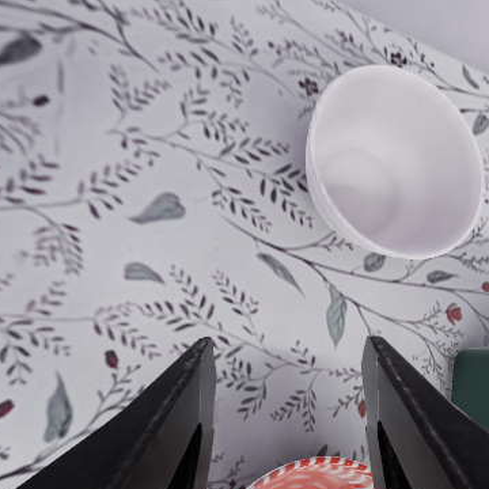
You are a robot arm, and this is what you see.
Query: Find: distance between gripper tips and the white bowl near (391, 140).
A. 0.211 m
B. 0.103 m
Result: A. 0.211 m
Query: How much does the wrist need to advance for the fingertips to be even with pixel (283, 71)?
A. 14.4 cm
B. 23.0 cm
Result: B. 23.0 cm
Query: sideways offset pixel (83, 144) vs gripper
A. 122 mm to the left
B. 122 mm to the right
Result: A. 122 mm to the left
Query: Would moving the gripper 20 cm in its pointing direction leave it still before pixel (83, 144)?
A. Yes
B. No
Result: B. No
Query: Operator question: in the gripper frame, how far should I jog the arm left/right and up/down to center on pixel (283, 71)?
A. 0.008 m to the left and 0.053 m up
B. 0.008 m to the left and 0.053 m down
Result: A. 0.008 m to the left and 0.053 m up
